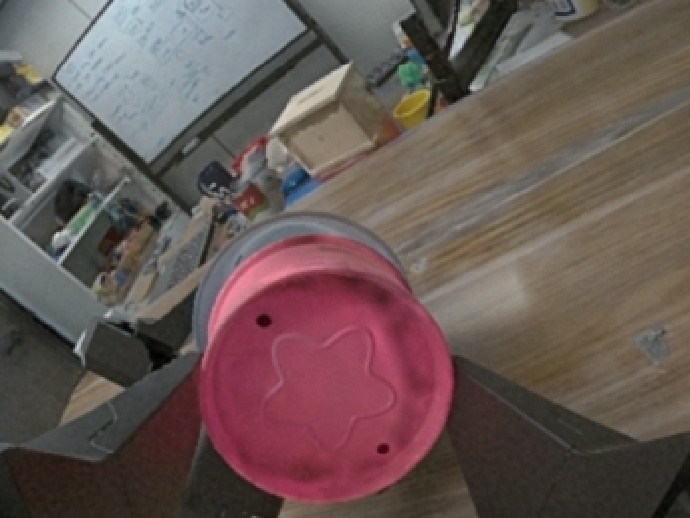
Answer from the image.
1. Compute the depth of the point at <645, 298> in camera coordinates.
25.3 cm
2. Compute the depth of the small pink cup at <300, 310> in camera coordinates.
9.9 cm
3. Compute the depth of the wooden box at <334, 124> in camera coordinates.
71.7 cm
